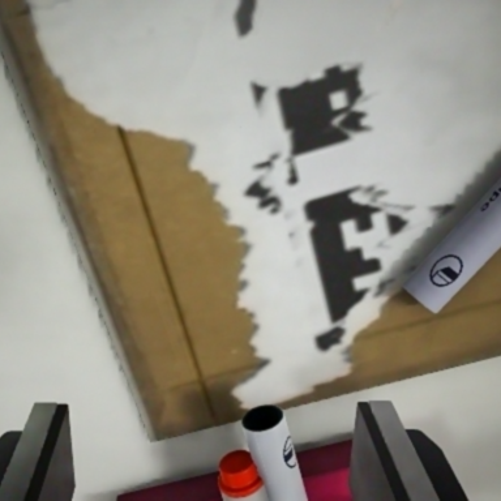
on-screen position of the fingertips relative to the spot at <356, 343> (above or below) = below
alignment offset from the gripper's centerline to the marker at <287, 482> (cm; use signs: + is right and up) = [3, -8]
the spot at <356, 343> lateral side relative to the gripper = right
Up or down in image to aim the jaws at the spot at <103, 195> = up
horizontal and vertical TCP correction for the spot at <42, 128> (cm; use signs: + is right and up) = [-6, 5]
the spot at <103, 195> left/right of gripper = left
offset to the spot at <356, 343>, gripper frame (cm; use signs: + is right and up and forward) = [6, -4, 11]
